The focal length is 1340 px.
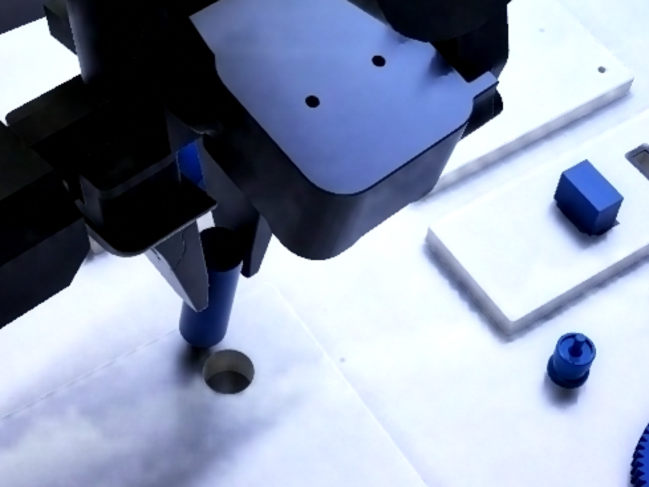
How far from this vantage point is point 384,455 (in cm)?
42.9

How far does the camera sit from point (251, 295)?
0.461m

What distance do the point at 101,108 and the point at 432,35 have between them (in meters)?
0.119

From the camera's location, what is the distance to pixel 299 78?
11.62 inches

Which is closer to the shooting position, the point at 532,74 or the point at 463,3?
the point at 463,3

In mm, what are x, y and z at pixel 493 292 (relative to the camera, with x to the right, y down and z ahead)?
(60, 17, 474)

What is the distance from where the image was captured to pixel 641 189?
19.94 inches

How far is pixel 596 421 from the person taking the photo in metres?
0.457

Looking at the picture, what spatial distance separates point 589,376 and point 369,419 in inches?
3.33

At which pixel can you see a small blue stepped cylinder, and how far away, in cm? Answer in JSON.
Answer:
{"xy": [567, 352], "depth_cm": 45.6}

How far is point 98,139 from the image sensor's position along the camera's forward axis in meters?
0.339

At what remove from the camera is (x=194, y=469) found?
42.2 cm

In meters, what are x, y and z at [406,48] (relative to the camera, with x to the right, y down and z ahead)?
(0.019, -0.045, 0.305)

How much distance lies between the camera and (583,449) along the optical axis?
45.0cm

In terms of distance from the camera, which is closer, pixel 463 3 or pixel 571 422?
pixel 463 3

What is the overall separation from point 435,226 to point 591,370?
3.00 inches

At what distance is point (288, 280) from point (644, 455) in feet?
0.450

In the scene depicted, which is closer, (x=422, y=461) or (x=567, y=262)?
(x=422, y=461)
